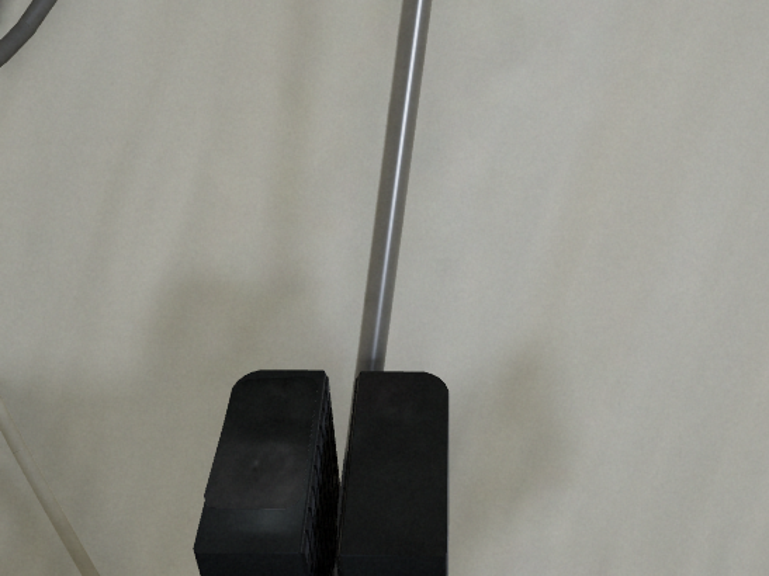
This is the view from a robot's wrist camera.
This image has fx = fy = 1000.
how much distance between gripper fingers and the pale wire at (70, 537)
58 millimeters.

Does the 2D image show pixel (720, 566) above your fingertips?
No.

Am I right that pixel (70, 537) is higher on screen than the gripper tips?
No.

